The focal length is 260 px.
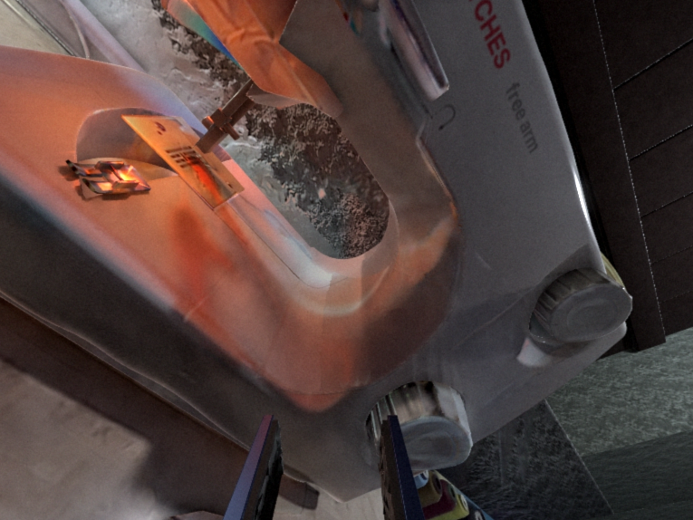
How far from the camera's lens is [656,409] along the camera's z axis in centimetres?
66.0

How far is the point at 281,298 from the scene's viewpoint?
0.638 feet

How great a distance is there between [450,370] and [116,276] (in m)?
0.18

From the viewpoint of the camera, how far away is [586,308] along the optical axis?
5.85 inches

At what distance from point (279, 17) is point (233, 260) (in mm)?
131

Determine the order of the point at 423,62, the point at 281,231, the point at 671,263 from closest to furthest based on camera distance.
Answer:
the point at 423,62, the point at 281,231, the point at 671,263

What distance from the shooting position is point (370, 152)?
0.14 m

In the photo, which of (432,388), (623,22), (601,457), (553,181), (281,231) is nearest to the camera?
(553,181)

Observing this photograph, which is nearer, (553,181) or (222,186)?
(553,181)

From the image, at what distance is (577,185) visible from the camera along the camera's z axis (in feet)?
0.44

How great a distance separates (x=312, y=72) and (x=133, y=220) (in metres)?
0.11

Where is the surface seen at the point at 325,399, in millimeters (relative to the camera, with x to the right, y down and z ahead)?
(-13, 86, 155)

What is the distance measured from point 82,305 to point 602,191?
79.6cm

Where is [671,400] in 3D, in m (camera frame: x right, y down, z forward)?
(0.835, 0.363, 0.655)

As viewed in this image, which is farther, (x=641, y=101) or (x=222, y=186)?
(x=641, y=101)

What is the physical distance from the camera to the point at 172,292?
0.409 feet

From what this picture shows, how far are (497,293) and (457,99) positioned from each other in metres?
0.10

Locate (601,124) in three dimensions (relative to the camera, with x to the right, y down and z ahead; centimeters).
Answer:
(47.4, -25.0, 47.6)

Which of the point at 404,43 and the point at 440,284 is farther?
the point at 440,284

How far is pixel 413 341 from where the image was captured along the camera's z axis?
0.15 m

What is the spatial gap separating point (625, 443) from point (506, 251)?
36.98 inches

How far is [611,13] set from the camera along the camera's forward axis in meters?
0.41

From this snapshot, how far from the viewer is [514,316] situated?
158 mm
